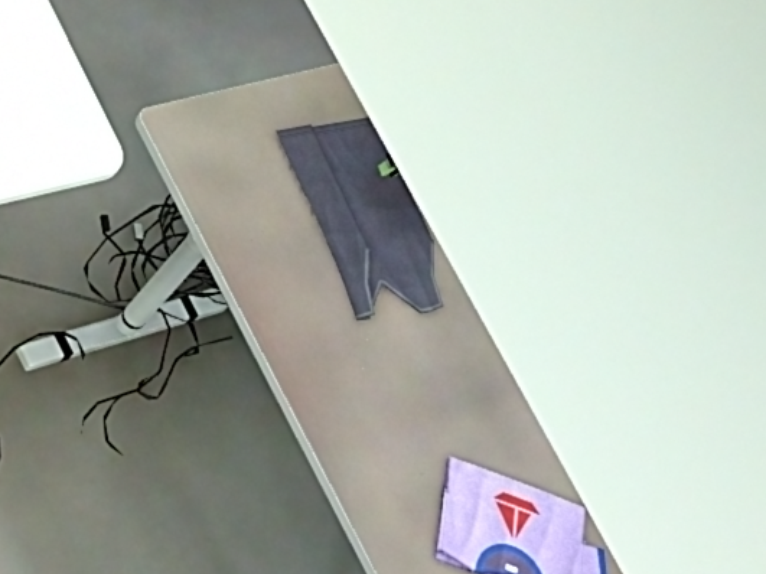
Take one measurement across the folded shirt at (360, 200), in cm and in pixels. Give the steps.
Real size ≈ 39.1 cm
Edges: (328, 124), (404, 301)
Apparent size = √((404 - 328)² + (301 - 124)²) = 193 px
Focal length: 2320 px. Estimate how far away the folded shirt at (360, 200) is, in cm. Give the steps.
Distance from the camera = focal length × real size / apparent size = 2320 × 39.1 / 193 = 470.0 cm
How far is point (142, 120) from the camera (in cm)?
431.7
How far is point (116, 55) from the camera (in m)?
5.466
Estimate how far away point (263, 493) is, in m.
5.180
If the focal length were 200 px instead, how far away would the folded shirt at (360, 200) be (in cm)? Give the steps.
Distance from the camera = focal length × real size / apparent size = 200 × 39.1 / 193 = 40.5 cm
